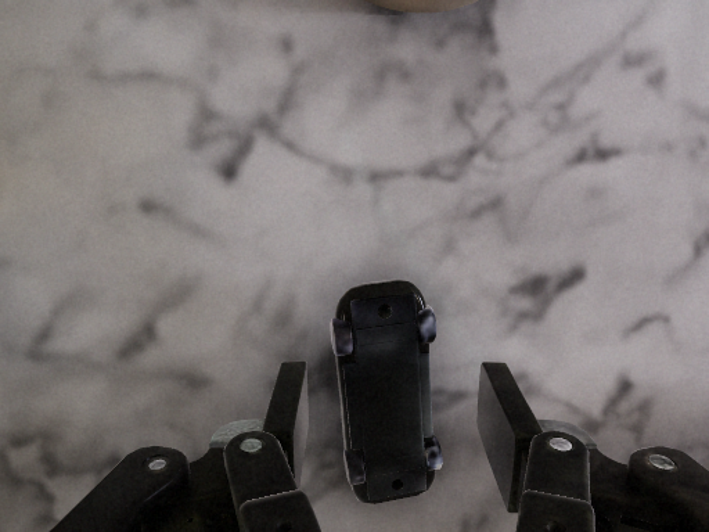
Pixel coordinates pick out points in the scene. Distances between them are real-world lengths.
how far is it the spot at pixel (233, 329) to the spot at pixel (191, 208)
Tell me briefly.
Looks like 3.8 cm.
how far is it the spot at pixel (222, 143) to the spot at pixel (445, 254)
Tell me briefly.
Looks like 7.6 cm.
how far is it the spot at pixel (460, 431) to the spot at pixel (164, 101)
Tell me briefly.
Looks like 13.9 cm.
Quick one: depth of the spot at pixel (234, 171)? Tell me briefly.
Roughly 17.3 cm from the viewpoint.
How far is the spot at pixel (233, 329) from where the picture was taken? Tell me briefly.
Somewhere near 17.9 cm.
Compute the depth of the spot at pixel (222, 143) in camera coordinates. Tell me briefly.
Somewhere near 17.2 cm.
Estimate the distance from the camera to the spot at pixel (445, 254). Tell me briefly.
I'd estimate 18.7 cm.
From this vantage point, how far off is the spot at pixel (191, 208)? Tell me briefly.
17.2 cm from the camera.
